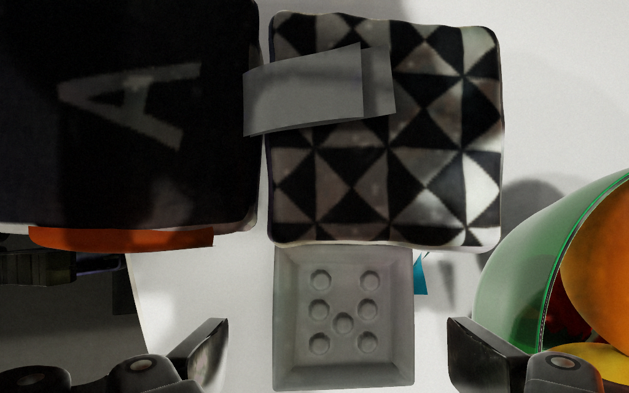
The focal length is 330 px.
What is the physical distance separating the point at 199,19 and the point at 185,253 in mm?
114

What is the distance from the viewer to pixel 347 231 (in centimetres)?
10.4

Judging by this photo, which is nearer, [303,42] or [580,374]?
[580,374]

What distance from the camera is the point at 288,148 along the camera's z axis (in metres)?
0.102

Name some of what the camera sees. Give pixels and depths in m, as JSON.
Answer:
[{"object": "green bowl", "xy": [518, 296], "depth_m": 0.117}]

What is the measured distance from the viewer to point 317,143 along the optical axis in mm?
104

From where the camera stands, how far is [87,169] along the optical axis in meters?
0.092

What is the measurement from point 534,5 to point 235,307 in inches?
10.32

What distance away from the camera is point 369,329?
131 millimetres

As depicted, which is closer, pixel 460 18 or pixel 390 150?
pixel 390 150

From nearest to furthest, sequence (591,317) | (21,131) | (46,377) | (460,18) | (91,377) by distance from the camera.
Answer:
(46,377) < (21,131) < (591,317) < (460,18) < (91,377)

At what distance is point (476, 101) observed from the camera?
4.27 inches

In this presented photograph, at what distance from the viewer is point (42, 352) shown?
0.807m

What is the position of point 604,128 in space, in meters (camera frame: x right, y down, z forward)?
(0.187, -0.044, 0.213)

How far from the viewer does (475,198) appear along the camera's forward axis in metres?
0.105

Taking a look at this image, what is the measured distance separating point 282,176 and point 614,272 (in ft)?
0.350

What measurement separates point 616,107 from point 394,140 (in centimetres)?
20.8

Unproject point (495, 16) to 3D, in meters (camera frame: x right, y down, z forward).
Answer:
(0.114, -0.114, 0.209)
